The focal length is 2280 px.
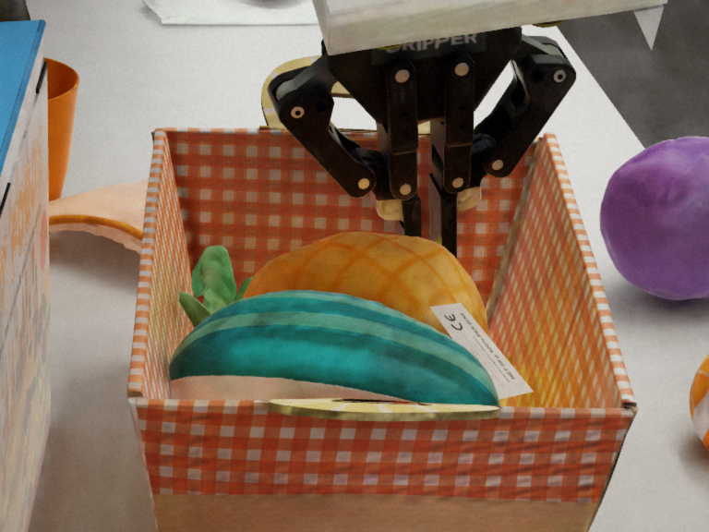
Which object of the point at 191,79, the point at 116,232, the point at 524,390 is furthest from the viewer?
the point at 191,79

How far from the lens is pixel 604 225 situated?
110.5 centimetres

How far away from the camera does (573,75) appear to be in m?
0.972

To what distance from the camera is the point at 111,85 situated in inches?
53.81

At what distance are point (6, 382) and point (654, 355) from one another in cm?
37.2

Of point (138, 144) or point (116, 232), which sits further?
point (138, 144)

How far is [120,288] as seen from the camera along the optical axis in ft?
3.632

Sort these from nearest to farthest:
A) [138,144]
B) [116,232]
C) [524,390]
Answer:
[524,390], [116,232], [138,144]

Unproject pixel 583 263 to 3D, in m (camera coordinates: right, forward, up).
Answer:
(0.091, 0.911, 0.001)

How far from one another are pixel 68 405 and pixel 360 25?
0.820 feet

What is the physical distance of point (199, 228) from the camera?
40.72 inches

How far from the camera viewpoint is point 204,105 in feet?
4.406

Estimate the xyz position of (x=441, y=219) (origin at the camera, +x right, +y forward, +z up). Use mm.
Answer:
(38, 999, 20)

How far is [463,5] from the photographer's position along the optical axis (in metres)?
0.845

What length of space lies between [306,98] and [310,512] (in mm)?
201

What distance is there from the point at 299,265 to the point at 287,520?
128mm

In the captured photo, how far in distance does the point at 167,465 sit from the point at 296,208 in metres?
0.250

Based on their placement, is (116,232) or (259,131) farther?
(116,232)

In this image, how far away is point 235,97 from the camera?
1.359 m

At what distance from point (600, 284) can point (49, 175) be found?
34.7cm

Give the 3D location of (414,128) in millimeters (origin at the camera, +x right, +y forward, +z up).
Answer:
(25, 963, 58)

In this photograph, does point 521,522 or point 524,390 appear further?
point 524,390

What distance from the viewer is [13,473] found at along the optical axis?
838 mm
